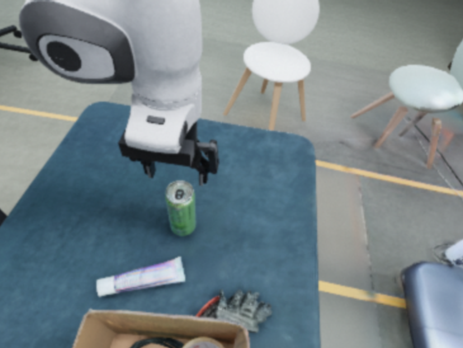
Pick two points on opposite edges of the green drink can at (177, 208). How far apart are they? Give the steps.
Real size ≈ 5.5 cm
Edge pixels: (167, 208), (195, 208)
Size in pixels = 195 − 167 = 28 px
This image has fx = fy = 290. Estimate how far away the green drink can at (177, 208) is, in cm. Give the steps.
Depth = focal length × real size ÷ size in pixels = 290 × 5.5 ÷ 28 = 57.0 cm
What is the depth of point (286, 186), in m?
0.81
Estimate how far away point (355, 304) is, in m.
1.39
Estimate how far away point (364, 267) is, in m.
1.51
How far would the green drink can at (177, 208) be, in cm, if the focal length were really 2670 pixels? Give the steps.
Depth = focal length × real size ÷ size in pixels = 2670 × 5.5 ÷ 28 = 524.5 cm
